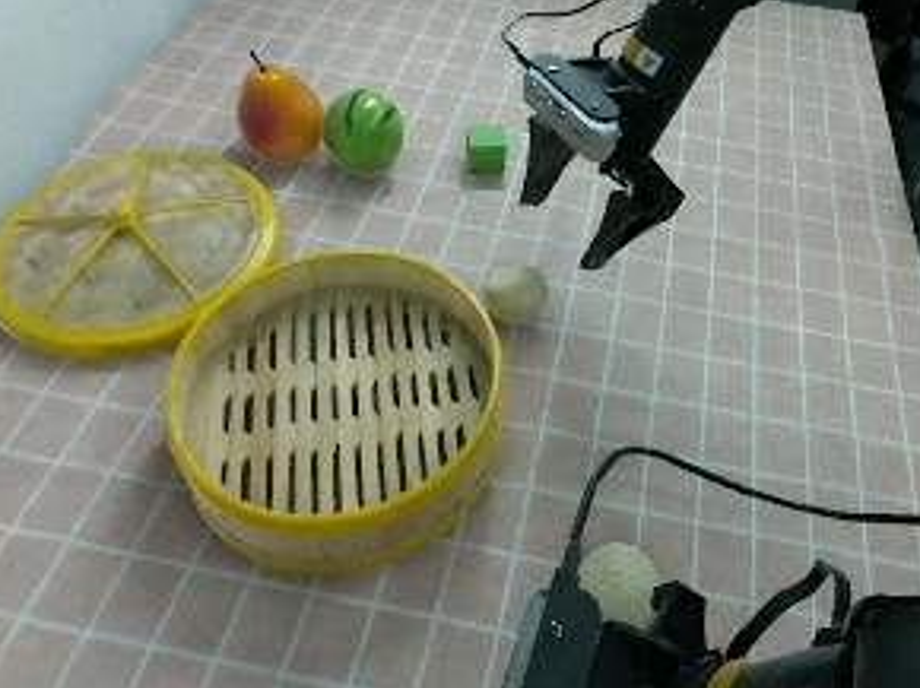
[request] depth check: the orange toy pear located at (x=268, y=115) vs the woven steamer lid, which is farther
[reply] The orange toy pear is farther.
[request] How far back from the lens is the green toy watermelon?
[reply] Maybe 28.4 inches.
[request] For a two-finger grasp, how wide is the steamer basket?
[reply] 8.6 inches
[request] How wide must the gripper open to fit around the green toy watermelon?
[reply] Close to 2.9 inches.
